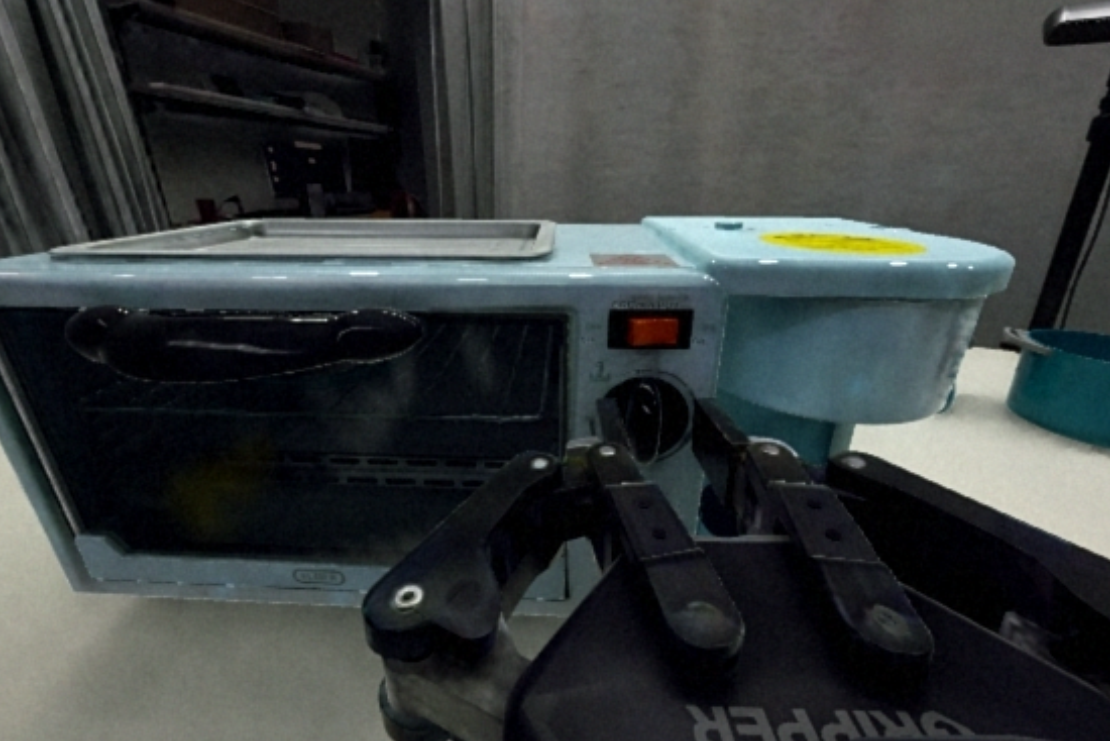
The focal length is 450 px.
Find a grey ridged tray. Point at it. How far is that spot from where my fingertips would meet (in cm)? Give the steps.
Where the fingertips would meet: pixel (655, 425), depth ≈ 16.7 cm
Grey ridged tray: pixel (507, 233), depth ≈ 31.9 cm
Ahead = object depth − fingertip depth = 31.9 − 16.7 = 15.2 cm
Right of the fingertips ≈ -6.5 cm
Down from the fingertips ≈ -10.7 cm
Total distance = √(ahead² + right² + down²) = √(15.2² + (-6.5)² + (-10.7)²) = 19.7 cm
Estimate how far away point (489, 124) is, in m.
1.18
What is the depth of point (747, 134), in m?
0.94
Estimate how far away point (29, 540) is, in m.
0.32
